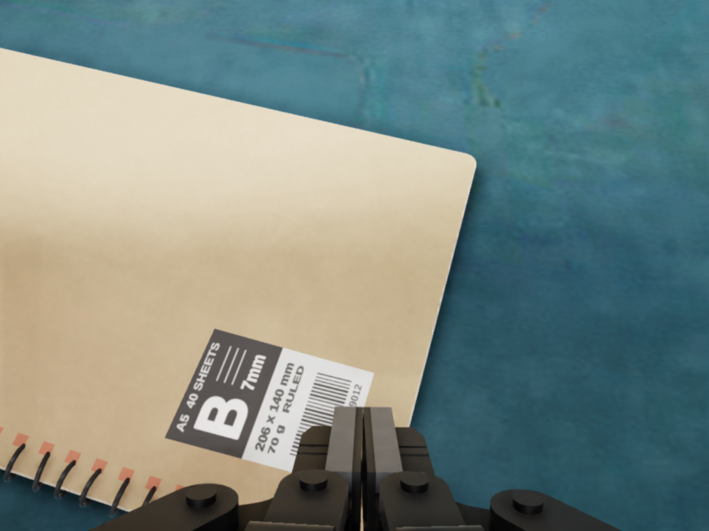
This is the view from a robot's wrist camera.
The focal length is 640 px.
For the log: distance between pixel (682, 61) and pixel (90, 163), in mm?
243
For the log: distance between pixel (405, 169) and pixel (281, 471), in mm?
114
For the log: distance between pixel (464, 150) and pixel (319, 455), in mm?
152
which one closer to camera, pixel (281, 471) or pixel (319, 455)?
pixel (319, 455)
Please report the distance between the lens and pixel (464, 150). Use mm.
250
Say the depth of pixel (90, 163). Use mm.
235
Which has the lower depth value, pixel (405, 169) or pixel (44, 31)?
pixel (405, 169)
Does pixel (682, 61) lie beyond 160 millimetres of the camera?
yes
